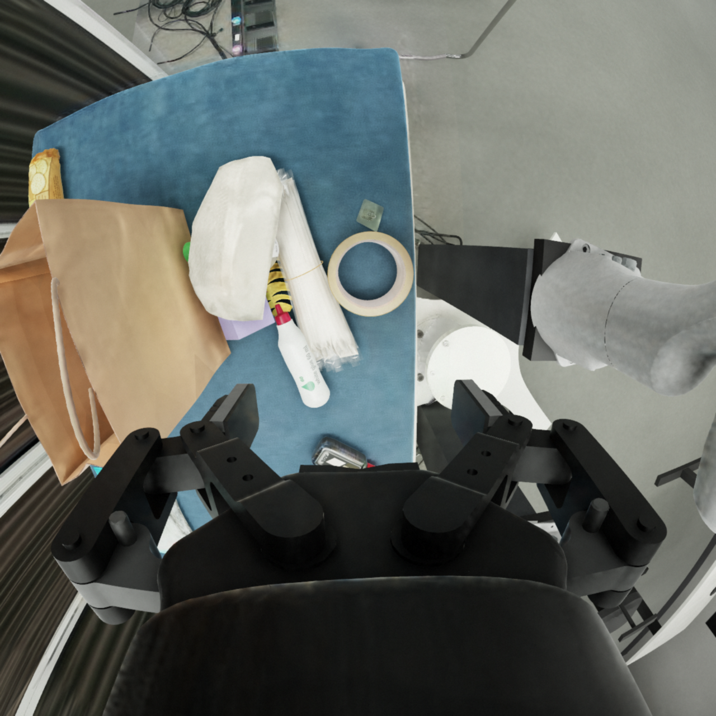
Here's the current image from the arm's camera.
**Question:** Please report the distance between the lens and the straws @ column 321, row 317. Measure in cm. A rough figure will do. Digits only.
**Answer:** 41

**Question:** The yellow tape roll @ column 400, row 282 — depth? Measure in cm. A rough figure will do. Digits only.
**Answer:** 40

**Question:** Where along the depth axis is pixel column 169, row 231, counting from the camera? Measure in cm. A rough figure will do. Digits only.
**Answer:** 36

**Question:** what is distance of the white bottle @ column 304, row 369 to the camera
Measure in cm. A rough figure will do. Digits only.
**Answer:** 43

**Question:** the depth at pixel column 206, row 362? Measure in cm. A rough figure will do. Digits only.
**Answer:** 38

